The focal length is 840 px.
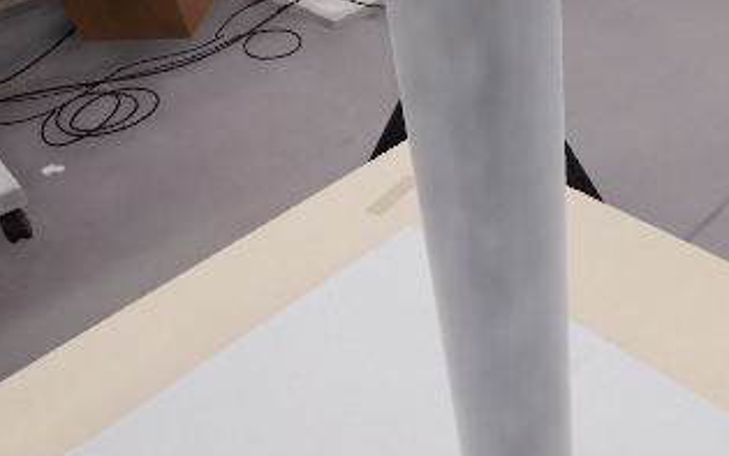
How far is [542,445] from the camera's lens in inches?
4.90

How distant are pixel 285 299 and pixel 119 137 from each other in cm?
147.6

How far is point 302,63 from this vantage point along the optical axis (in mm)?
2007

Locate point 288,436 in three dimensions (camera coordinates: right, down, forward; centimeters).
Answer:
(-3.1, 8.8, 37.0)

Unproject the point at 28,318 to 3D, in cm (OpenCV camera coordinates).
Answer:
(-52.6, 14.4, 146.6)

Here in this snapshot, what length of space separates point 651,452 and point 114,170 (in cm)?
156.5

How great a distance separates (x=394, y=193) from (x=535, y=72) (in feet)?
1.442

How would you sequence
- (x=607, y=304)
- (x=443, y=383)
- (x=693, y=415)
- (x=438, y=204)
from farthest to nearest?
1. (x=607, y=304)
2. (x=443, y=383)
3. (x=693, y=415)
4. (x=438, y=204)

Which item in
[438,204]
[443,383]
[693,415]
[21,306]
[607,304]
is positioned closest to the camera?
[438,204]

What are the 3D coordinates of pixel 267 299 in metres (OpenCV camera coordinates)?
(-0.050, 0.038, 0.469)

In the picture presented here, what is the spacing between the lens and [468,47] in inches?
3.30

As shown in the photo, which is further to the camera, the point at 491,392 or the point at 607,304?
the point at 607,304

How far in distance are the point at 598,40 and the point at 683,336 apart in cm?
166.0

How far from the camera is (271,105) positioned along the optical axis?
6.169ft

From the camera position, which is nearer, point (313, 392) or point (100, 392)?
point (313, 392)

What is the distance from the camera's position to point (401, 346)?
1.310 ft

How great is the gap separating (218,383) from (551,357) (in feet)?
0.999

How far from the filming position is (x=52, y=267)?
5.108ft

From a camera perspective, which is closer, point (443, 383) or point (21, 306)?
point (443, 383)

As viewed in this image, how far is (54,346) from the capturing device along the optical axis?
4.620 feet

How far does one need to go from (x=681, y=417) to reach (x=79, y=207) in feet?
4.909

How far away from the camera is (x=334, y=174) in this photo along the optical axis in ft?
5.435

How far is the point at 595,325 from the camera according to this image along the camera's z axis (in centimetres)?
41.5
